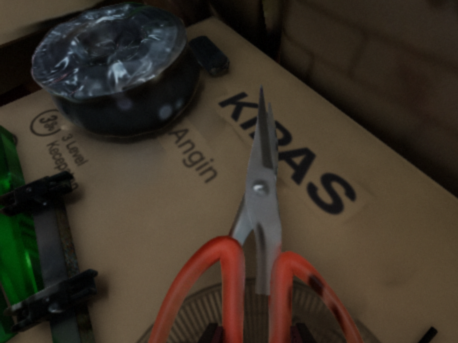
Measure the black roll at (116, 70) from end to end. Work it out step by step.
True size ≈ 13.0 cm
Endpoints: (44, 88), (193, 53)
Size in pixels = sqrt((193 - 44)^2 + (88 - 53)^2) = 153 px
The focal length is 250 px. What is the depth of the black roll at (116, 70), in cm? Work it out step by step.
Distance = focal length * true size / size in pixels = 250 * 13.0 / 153 = 21.2 cm
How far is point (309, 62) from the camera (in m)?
0.27
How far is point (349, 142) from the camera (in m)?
0.24
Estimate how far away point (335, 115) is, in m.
0.26
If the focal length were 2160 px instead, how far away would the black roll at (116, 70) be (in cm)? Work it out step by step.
Distance = focal length * true size / size in pixels = 2160 * 13.0 / 153 = 183.5 cm
